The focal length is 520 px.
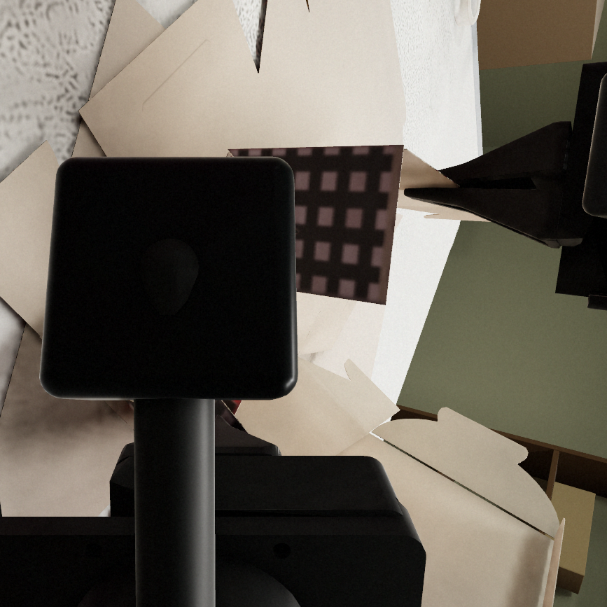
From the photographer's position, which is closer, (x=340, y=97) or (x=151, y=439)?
(x=151, y=439)

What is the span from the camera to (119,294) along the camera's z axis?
0.08 meters

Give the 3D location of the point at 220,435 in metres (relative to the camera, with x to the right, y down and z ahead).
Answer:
(-0.026, 0.040, 0.158)

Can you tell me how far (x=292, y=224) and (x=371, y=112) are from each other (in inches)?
16.97

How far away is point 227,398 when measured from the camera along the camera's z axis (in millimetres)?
83

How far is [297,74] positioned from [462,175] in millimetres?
165

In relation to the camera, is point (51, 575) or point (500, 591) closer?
point (51, 575)

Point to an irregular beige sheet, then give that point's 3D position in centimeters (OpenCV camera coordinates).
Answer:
[164,108], at (-7.1, -9.8, 25.5)

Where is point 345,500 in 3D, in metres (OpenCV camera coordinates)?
(0.009, 0.045, 0.122)

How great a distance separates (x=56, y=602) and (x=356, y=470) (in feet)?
0.25

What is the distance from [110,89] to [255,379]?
196 millimetres

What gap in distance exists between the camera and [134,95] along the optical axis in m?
0.24

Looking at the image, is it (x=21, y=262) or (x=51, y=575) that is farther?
(x=21, y=262)

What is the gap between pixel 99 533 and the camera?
0.11 meters

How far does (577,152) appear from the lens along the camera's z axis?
8.75 inches

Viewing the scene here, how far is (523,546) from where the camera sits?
12.53 inches

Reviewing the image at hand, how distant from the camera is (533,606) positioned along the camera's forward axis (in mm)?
267

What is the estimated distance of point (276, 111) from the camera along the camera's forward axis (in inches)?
13.56

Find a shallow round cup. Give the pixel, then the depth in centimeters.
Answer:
(463, 8), 66.1 centimeters
